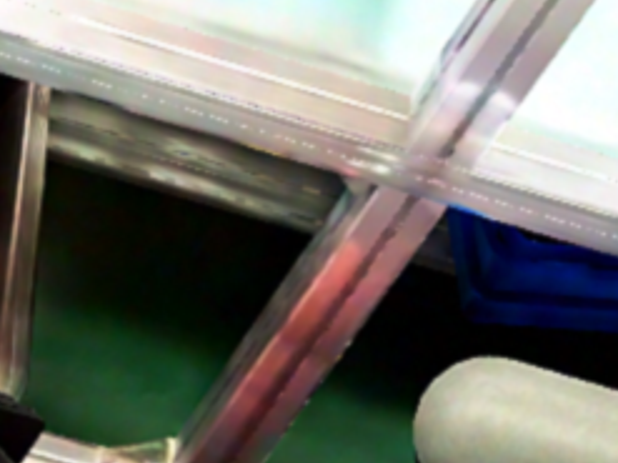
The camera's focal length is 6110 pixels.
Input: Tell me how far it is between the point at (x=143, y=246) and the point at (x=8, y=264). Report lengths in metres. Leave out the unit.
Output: 0.14
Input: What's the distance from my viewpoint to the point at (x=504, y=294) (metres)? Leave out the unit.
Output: 3.80
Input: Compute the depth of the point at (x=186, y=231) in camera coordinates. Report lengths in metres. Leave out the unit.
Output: 3.83
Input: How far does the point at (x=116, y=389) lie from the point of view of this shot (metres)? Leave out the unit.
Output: 3.75
